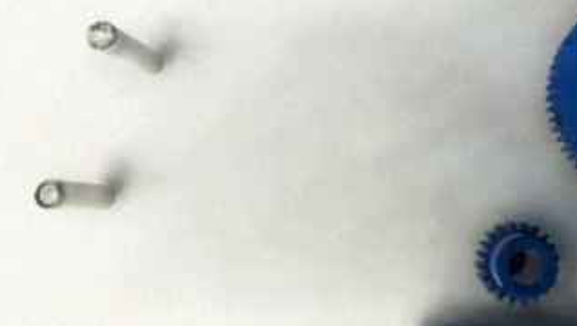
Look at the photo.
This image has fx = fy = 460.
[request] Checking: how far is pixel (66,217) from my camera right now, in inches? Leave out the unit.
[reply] 6.3
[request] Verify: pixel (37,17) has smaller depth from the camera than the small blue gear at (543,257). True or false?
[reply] False.
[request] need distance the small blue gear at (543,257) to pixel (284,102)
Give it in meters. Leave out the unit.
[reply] 0.086
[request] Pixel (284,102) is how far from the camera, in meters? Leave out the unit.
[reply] 0.143
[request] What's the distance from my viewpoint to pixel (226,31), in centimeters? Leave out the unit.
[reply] 15.2
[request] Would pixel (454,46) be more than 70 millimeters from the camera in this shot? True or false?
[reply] True.
